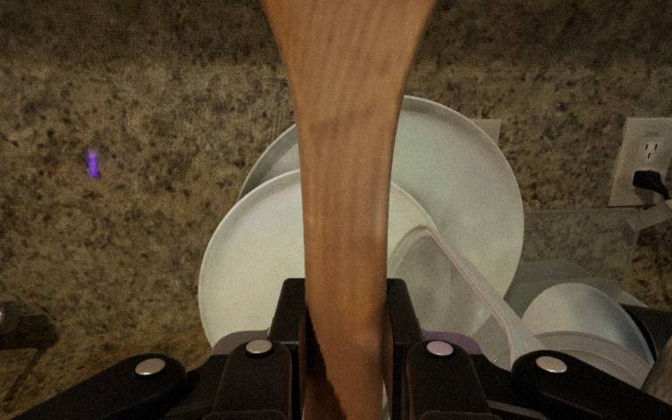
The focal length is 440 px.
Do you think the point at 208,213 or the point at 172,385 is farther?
the point at 208,213

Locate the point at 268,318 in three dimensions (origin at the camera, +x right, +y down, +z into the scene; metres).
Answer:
(-0.057, 0.091, 0.367)

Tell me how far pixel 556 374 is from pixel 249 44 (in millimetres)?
445

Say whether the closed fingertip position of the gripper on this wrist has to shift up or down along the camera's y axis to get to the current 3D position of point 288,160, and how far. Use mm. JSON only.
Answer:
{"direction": "up", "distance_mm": 71}

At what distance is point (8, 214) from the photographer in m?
0.48

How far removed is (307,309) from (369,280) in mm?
19

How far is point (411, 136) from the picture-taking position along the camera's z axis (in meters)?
0.37

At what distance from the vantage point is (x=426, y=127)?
36.9cm

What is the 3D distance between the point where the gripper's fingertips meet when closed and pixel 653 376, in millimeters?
128

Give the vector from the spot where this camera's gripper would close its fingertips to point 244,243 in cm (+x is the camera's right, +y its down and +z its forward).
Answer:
(-7.7, -0.3, 22.5)

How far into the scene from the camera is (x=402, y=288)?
0.384ft

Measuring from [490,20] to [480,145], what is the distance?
0.18 meters

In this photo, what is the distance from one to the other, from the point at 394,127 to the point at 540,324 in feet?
1.14

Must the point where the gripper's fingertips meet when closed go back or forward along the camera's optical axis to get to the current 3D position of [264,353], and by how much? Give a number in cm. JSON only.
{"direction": "back", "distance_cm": 4.9}

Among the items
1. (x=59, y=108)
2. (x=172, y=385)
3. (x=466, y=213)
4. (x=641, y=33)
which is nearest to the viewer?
(x=172, y=385)

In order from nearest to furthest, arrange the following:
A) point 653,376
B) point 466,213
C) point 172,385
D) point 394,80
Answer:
point 172,385 < point 394,80 < point 653,376 < point 466,213

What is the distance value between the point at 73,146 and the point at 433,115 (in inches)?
14.79

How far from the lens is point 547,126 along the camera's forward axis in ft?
1.70

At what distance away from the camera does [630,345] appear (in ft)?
0.95

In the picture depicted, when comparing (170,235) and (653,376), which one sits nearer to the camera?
(653,376)

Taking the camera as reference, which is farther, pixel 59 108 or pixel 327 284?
pixel 59 108

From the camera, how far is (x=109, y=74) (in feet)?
1.46

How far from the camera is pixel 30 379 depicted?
18.68 inches

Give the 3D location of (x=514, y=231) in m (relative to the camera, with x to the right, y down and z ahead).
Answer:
(0.163, 0.020, 0.399)

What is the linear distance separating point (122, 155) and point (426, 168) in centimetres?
32.6

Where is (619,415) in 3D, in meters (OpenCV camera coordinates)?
(0.042, 0.030, 0.064)

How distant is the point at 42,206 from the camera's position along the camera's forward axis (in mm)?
483
